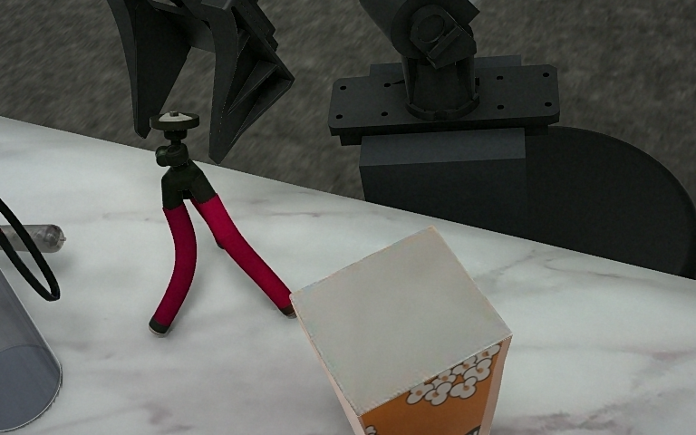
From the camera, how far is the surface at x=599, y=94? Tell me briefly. Its depth is about 2.03 m.
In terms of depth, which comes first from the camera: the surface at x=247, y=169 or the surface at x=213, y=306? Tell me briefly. The surface at x=213, y=306 is nearer.
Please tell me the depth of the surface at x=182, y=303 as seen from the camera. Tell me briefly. About 0.80 m.
